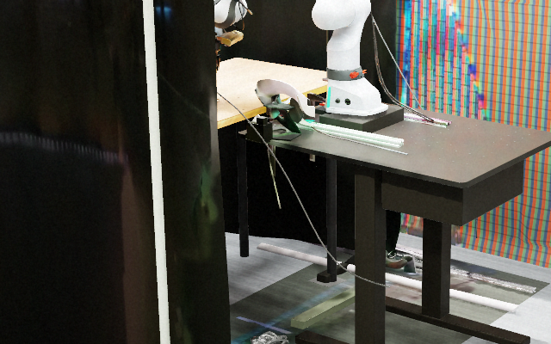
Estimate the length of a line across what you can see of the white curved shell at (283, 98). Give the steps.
Physical span ≈ 22.2 cm
Edges: (256, 83), (315, 116)
Apparent span = sqrt((315 - 256)^2 + (116 - 83)^2) = 68 px
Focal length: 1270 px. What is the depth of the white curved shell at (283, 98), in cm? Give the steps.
Distance = focal length * physical span / apparent span = 1270 * 22.2 / 68 = 414.6 cm
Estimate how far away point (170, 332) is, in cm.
414.3
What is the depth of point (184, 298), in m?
4.08
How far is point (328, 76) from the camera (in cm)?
431.6
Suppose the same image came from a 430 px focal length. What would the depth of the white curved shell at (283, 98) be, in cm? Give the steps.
Distance = focal length * physical span / apparent span = 430 * 22.2 / 68 = 140.4 cm
